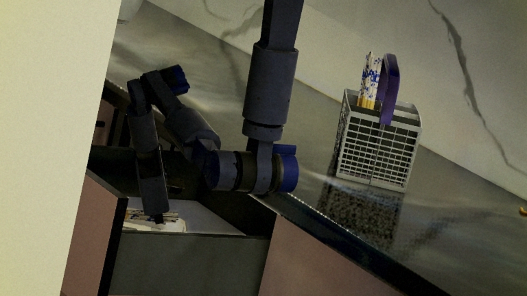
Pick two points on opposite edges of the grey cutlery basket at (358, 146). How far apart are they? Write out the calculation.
Actual size ≈ 24.2 cm
Edge pixels: (365, 183), (396, 56)
Apparent size = √((396 − 365)² + (183 − 56)²) = 131 px
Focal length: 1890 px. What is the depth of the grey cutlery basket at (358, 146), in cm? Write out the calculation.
Depth = focal length × actual size ÷ apparent size = 1890 × 24.2 ÷ 131 = 349.1 cm
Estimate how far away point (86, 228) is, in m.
3.206
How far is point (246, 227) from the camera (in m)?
3.694
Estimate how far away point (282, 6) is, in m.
2.972
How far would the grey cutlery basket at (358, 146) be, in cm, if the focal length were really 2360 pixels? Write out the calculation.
Depth = focal length × actual size ÷ apparent size = 2360 × 24.2 ÷ 131 = 436.0 cm
